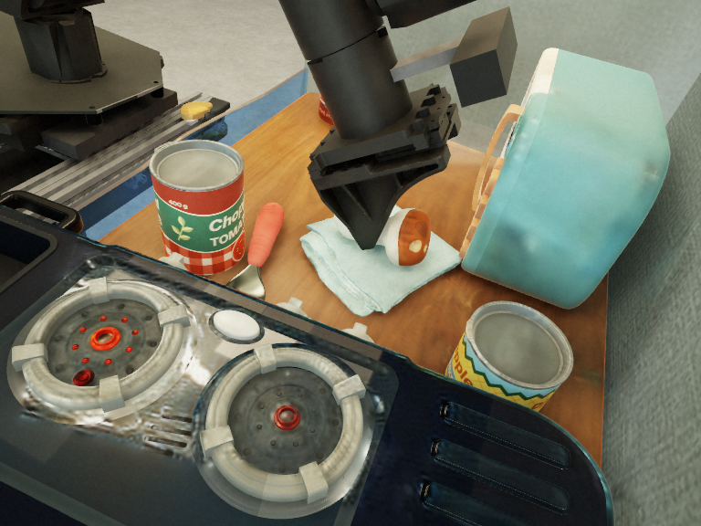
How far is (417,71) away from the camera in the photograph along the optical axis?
29.8 cm

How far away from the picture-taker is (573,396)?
1.116ft

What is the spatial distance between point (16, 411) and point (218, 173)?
0.623 feet

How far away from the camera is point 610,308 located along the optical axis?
1.406 feet

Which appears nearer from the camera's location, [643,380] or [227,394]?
[227,394]

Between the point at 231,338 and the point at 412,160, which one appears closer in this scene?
the point at 231,338

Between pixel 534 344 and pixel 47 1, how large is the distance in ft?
1.487

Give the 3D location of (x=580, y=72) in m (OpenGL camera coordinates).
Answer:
(0.191, 0.159, -0.392)

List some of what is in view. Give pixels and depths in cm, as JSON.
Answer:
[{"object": "teal toy microwave", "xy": [596, 185], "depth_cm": 31.2}, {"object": "red-handled spoon", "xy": [266, 232], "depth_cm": 39.5}]

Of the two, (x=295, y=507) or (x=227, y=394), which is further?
(x=227, y=394)

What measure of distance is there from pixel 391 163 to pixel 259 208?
16.7 cm

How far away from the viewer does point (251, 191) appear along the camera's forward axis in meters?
0.463

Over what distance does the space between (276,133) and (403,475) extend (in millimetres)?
425

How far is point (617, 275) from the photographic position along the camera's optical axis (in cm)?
44.5

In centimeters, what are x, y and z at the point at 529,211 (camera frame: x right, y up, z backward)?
(12.8, 3.7, -33.6)

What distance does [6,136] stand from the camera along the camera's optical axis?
41.1 cm

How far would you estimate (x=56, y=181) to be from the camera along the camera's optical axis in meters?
0.419

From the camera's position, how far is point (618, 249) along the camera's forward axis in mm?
329
